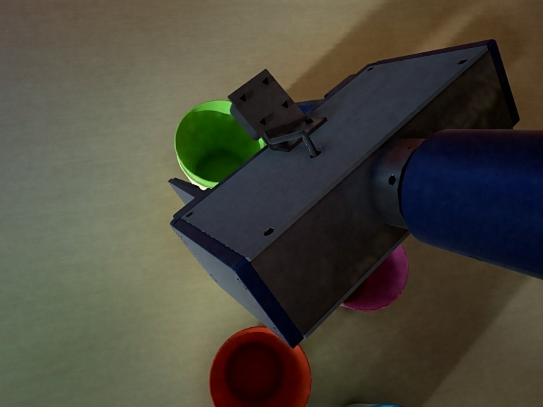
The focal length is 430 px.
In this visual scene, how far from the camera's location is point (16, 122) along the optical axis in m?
0.45

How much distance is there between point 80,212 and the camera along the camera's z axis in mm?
433

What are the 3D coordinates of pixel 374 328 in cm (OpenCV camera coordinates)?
(10.2, 12.4, 42.9)

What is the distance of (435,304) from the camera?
0.44 m

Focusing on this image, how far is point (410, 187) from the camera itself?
14.5 cm

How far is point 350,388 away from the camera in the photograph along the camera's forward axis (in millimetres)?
410

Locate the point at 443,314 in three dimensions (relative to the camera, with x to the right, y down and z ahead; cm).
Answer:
(17.6, 11.4, 44.1)

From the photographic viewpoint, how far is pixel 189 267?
1.404 ft

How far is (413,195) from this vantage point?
14.4cm

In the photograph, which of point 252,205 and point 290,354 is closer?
point 252,205

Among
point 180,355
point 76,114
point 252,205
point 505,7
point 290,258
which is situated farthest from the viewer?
point 505,7

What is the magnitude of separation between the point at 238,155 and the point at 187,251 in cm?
11.0

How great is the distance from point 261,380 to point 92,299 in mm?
176

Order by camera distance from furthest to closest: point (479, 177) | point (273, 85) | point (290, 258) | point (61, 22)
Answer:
1. point (61, 22)
2. point (273, 85)
3. point (290, 258)
4. point (479, 177)

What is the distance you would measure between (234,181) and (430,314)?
12.32 inches

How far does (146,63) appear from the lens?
1.611ft

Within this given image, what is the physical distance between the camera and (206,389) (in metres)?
0.40

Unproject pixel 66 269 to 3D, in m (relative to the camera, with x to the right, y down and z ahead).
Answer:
(-0.197, 0.064, 0.415)

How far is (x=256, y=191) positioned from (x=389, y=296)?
0.720ft

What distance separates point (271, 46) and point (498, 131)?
1.381 ft

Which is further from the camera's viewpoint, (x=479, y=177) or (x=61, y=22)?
(x=61, y=22)

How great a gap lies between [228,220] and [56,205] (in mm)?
320

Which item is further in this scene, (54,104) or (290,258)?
(54,104)
